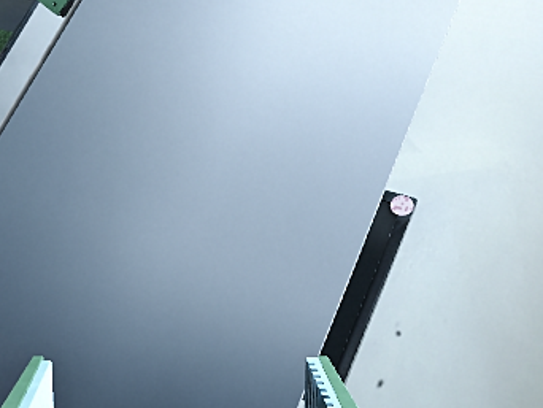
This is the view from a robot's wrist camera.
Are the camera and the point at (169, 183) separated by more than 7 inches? Yes.
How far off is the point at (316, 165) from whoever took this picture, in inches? 11.2 inches.
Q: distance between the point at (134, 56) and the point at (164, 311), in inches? 4.3 inches.
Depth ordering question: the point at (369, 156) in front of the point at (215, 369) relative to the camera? No.
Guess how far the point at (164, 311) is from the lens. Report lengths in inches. 9.7 inches.
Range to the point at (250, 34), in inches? 10.8 inches.
